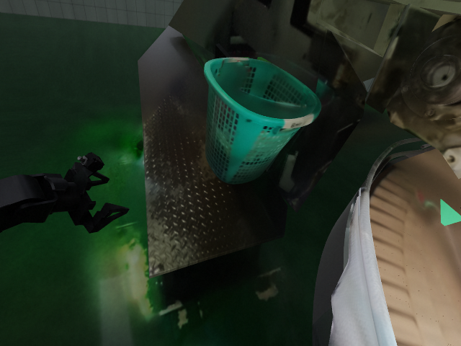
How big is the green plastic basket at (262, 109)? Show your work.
True size ≈ 47.0 cm
Edges: (262, 60), (264, 171)
Apparent size = √((264 − 262)² + (171 − 60)²) = 111 px
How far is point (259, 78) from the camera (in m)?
1.091
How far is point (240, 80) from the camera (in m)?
1.103
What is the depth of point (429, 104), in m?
0.400
